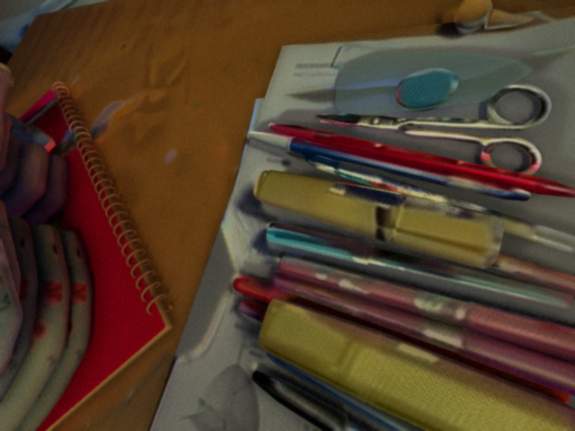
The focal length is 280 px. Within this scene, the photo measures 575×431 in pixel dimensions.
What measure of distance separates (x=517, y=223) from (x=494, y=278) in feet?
0.090

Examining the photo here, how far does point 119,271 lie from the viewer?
0.190m

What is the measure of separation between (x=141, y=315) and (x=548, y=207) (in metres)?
0.225

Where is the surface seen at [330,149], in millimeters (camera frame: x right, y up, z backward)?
(25, 39, -162)

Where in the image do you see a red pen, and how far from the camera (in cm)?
(506, 175), 12.9 cm

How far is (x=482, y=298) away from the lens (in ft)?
0.407

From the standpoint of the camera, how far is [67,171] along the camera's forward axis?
0.234 meters

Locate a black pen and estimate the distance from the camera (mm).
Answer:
(333, 419), 120 mm

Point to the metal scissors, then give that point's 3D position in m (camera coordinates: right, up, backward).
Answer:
(473,124), at (0.095, 0.047, -0.141)

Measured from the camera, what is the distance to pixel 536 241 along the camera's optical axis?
12.0 centimetres

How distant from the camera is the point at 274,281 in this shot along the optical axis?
0.483 ft

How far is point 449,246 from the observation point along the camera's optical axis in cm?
11.4

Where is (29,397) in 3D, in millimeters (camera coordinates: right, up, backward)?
(-137, -97, -146)

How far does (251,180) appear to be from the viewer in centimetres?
18.2

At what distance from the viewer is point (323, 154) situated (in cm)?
16.4

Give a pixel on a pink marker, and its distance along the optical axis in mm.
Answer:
(521,357), 105 mm

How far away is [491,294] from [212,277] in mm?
145

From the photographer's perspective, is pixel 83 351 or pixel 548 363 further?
pixel 83 351

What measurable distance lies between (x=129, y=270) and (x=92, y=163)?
115 millimetres

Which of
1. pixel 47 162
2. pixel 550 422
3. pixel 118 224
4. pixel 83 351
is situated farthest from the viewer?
pixel 47 162

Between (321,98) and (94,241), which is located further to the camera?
(94,241)
